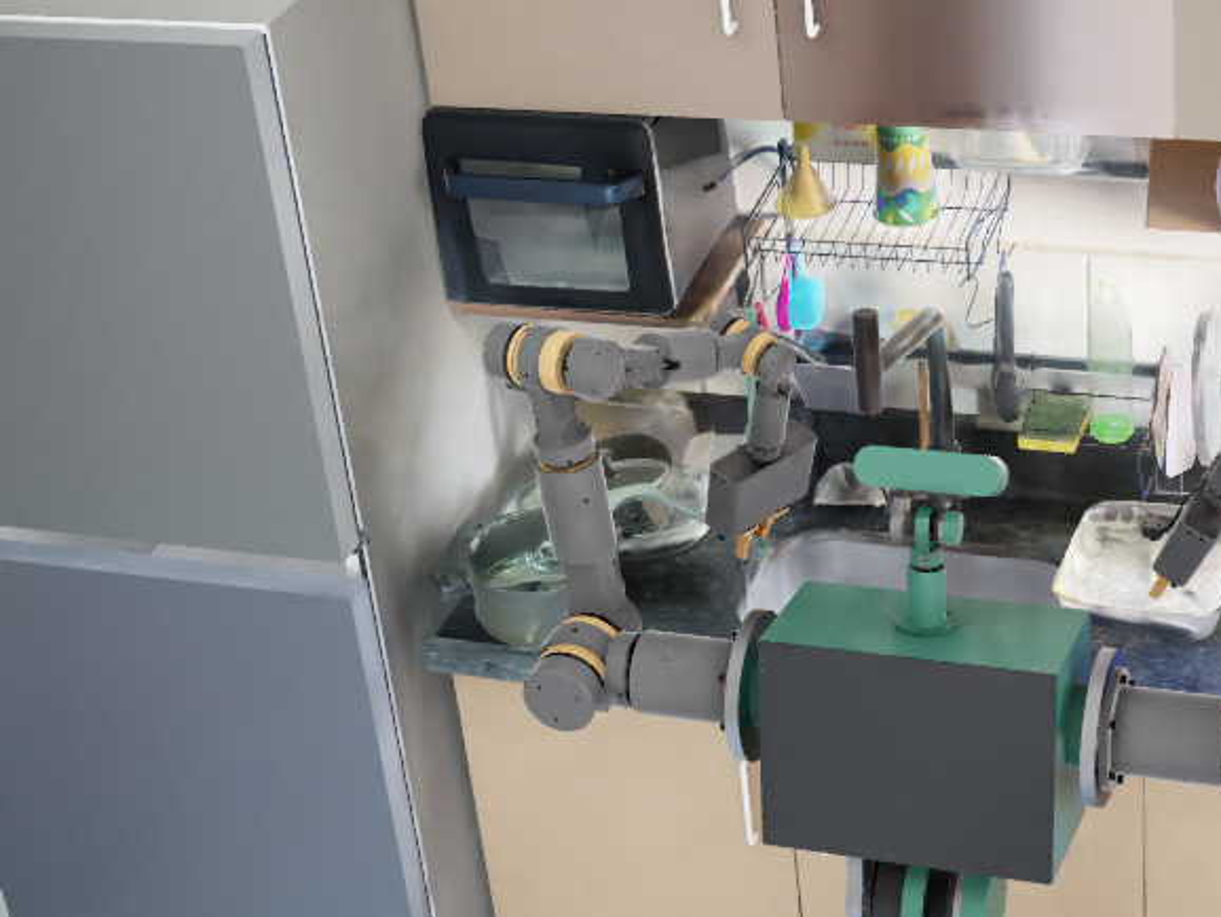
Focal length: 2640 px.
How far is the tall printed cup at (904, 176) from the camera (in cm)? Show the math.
Physical span ≈ 7.3 cm
Opposite edges: (874, 175), (933, 178)
Span in pixels = √((933 − 874)² + (178 − 175)²) = 59 px
Distance from the camera = focal length × physical span ÷ span in pixels = 2640 × 7.3 ÷ 59 = 326.6 cm
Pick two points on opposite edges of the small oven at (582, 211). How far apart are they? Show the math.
Physical span ≈ 40.0 cm
Opposite edges: (433, 205), (732, 218)
Span in pixels = √((732 − 433)² + (218 − 205)²) = 299 px
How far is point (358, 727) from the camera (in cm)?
333.4
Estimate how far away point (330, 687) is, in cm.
331.3
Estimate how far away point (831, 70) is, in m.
3.07
